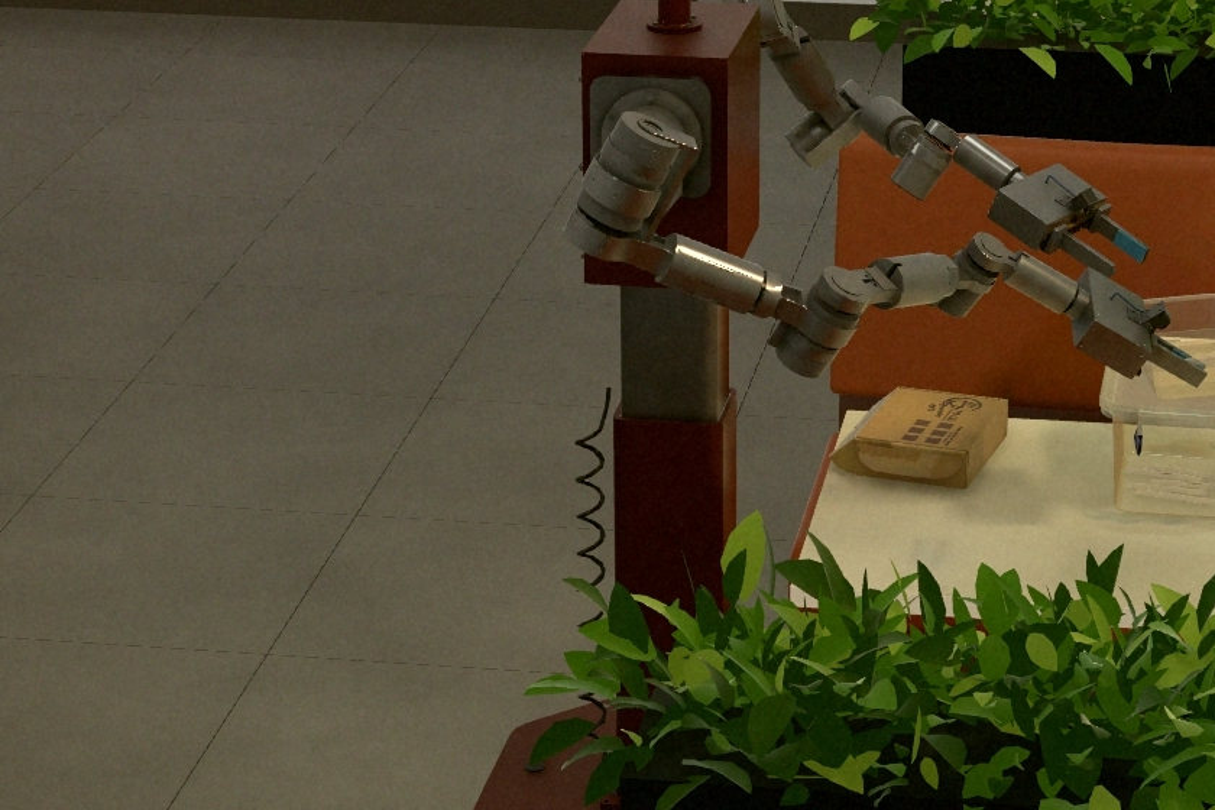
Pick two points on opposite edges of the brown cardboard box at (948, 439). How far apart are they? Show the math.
Physical span ≈ 19.3 cm
Endpoints: (855, 428), (999, 446)
Span in the image = √((999 − 855)² + (446 − 428)²) = 145 px
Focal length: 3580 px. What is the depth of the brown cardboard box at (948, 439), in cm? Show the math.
Depth = focal length × physical span / span in the image = 3580 × 19.3 / 145 = 476.5 cm
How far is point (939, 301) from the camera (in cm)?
429.9
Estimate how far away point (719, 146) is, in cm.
421.4
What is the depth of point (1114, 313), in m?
4.29
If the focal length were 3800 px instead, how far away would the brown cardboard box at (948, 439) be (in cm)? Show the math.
Depth = focal length × physical span / span in the image = 3800 × 19.3 / 145 = 505.8 cm
